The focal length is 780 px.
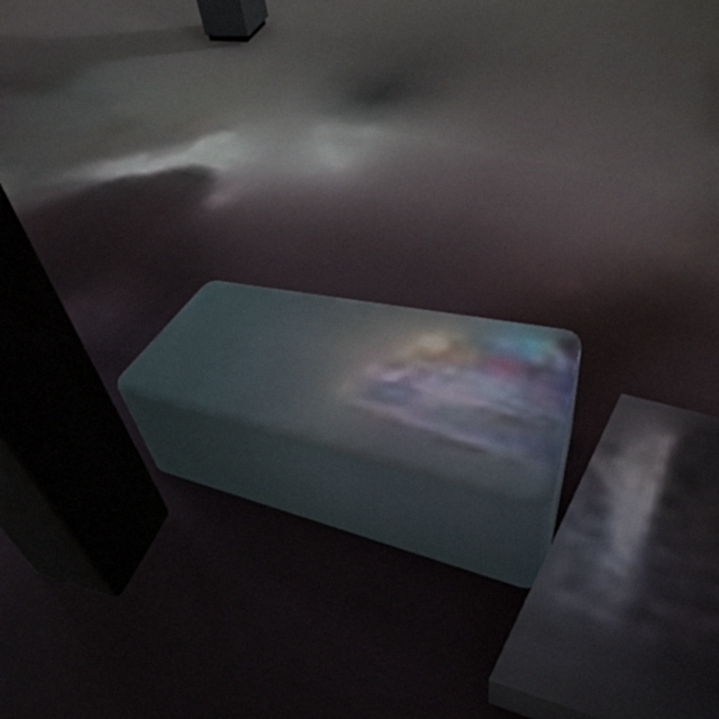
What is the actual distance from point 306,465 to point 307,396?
27 millimetres

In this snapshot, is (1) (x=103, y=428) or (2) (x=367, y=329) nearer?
(1) (x=103, y=428)

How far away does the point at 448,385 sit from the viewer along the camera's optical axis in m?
0.30

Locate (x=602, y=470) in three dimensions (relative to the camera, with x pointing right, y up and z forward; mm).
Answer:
(98, -45, 312)

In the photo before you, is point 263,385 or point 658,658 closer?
point 658,658

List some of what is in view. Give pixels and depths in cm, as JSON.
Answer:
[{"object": "rounded rectangular block", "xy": [334, 440], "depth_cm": 28.8}]

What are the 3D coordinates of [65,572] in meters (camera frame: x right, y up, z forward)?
(-0.120, -0.087, 0.317)

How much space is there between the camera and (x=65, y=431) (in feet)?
0.89

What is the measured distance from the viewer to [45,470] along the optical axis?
0.866ft

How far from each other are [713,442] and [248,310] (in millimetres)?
204

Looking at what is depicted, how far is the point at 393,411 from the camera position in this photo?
295 millimetres

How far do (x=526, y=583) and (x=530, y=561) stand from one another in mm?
17

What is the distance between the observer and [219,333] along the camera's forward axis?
338mm

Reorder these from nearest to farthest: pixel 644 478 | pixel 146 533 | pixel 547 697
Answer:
pixel 547 697 → pixel 644 478 → pixel 146 533

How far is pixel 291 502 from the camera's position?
0.33m

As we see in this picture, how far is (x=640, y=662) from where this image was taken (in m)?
0.26

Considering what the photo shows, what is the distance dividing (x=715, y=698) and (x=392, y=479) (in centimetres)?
12.5

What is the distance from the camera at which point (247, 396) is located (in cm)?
30.9
